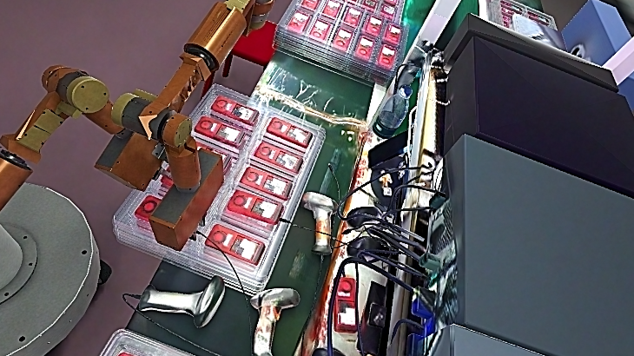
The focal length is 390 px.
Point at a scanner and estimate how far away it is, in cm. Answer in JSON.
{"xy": [192, 302], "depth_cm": 74.0}
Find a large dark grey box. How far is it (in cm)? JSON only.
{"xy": [538, 250], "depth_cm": 50.8}
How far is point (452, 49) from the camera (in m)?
0.866
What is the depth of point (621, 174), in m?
0.652
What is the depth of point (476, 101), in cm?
66.8
